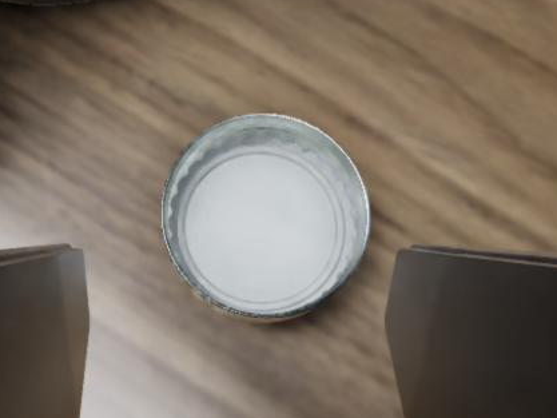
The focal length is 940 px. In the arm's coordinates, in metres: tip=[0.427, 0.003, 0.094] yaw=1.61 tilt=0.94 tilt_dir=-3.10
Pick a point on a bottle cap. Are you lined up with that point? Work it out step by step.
Bottle cap: pixel (282, 206)
Going straight down, the gripper lands at: (216, 340)
Offset right in the picture ≈ 0.013 m
Offset up in the picture ≈ 0.027 m
Picture right, in the arm's axes = (cos(yaw), sin(yaw)) = (cos(1.61), sin(1.61)) = (-0.039, 0.999)
Picture up, in the arm's axes = (-sin(yaw), cos(yaw)) = (-0.999, -0.039)
Move = offset right · picture right + offset up · picture up = 0.013 · (-0.039, 0.999) + 0.027 · (-0.999, -0.039) = (-0.027, 0.012) m
New position = tip + move = (0.427, 0.003) + (-0.027, 0.012) = (0.400, 0.015) m
Length of the move = √((-0.027)² + 0.012²) = 0.030 m
Lined up (within 0.02 m)? 0.030 ≥ 0.02, so no
